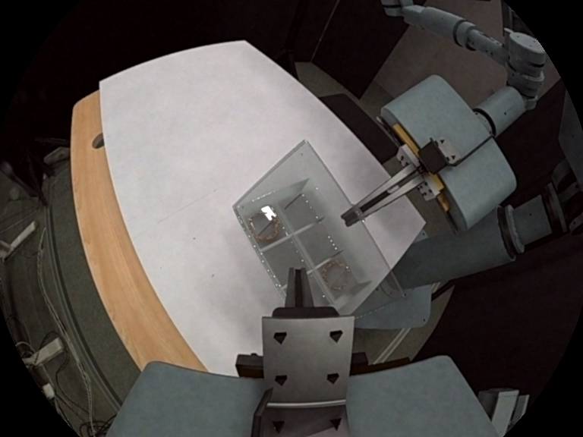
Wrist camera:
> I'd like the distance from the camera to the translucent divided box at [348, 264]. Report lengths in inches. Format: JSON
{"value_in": 7.5}
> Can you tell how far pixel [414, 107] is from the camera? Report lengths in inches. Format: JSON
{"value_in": 6.4}
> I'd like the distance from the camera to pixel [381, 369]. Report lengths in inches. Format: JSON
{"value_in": 2.7}
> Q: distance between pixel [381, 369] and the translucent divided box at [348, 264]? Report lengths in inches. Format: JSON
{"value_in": 4.8}
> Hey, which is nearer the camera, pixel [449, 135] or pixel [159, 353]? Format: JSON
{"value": "pixel [449, 135]"}
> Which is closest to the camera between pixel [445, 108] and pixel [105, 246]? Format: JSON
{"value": "pixel [445, 108]"}
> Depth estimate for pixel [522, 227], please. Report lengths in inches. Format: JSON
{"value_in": 11.2}
